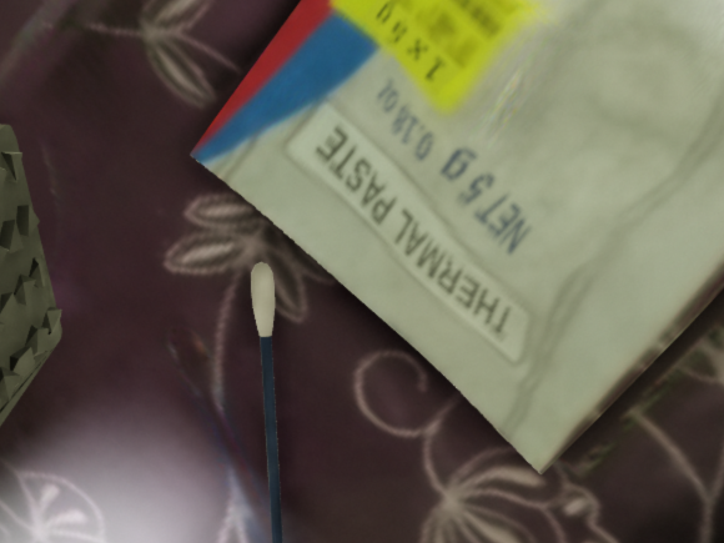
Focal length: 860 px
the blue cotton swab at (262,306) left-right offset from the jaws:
left: 0.034 meters
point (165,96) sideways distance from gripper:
left: 0.053 meters
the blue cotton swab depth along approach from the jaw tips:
0.065 meters
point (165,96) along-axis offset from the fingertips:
0.085 meters
